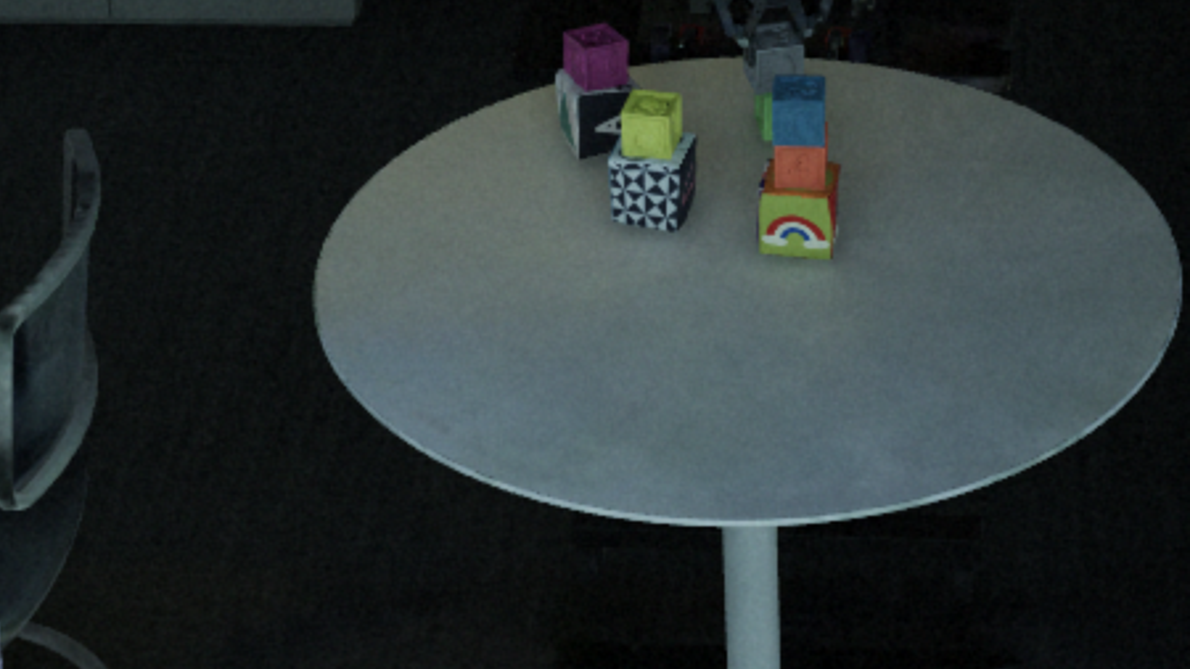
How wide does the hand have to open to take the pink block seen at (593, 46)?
7 cm.
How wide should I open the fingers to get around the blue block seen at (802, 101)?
5 cm.
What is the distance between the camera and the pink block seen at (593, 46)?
405 cm.
